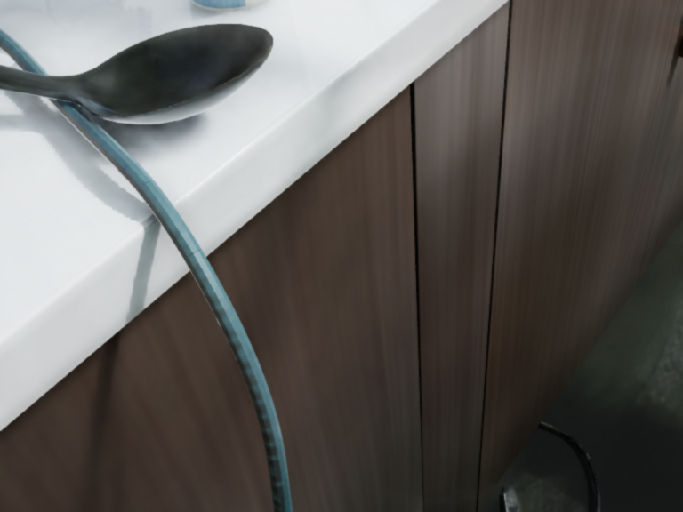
the blue cable located at (272,429) / the black spoon located at (200,58) distance = 18.7 cm.
the surface at (604,300) / the surface at (588,91) distance = 48.9 cm.
the surface at (593,148) depth (from camera) = 87.6 cm.
the blue cable located at (272,429) distance from lens = 38.1 cm.
the black spoon located at (200,58) distance from viewpoint = 42.3 cm.
